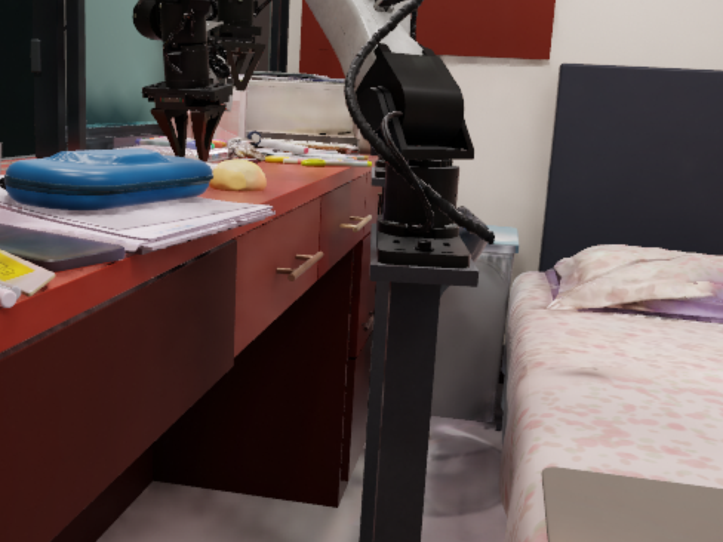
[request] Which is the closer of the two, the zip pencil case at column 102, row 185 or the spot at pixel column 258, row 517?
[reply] zip pencil case at column 102, row 185
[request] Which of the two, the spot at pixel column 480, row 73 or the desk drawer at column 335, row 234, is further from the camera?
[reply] spot at pixel column 480, row 73
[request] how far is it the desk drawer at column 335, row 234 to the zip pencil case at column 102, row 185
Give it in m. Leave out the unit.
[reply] 0.73
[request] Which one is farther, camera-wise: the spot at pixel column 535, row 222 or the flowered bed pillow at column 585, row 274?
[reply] spot at pixel column 535, row 222
